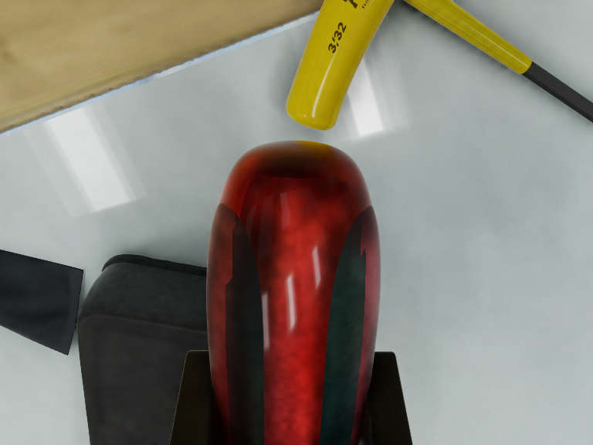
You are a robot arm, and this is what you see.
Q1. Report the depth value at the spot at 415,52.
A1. 141 mm.

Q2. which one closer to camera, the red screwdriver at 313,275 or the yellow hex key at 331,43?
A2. The red screwdriver.

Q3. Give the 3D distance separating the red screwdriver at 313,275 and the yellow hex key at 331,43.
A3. 64 mm.

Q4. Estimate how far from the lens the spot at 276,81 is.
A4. 148 mm.

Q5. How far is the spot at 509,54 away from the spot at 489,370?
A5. 108 mm.

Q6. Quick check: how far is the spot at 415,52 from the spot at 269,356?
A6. 89 mm.

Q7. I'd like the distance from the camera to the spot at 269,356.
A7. 94 mm.

